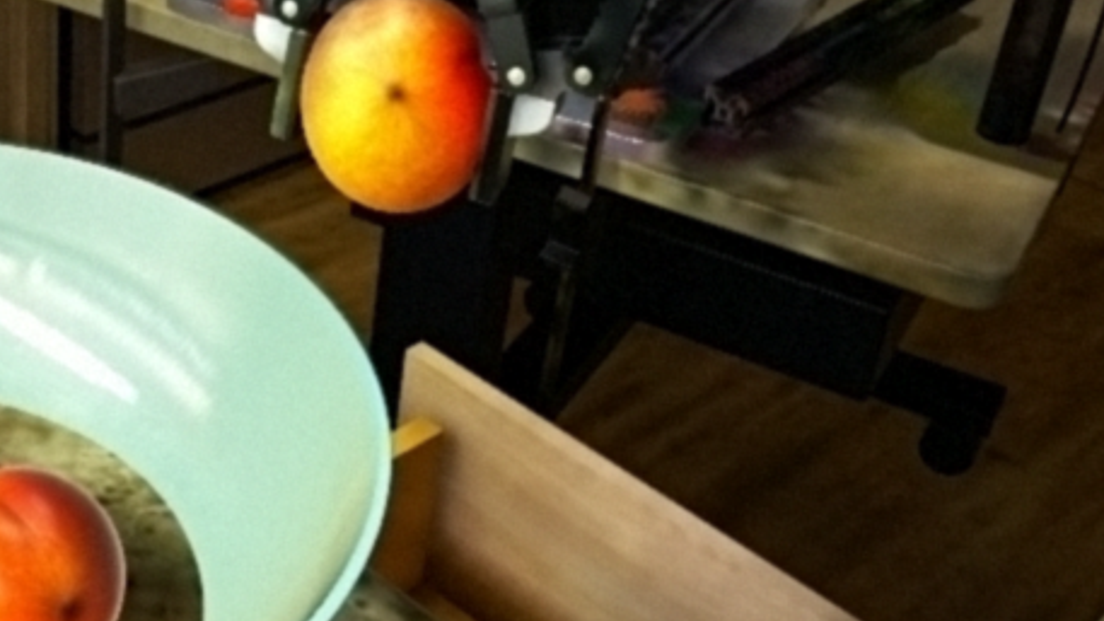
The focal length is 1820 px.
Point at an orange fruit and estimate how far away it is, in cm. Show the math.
Location: (382, 76)
Endpoints: (302, 79), (484, 118)
Apparent size = √((484 − 302)² + (118 − 79)²) = 186 px
True size ≈ 5.6 cm
Distance = focal length × true size ÷ apparent size = 1820 × 5.6 ÷ 186 = 54.8 cm
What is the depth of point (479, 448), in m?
0.790
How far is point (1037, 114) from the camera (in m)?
1.054
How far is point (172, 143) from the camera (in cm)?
246.3
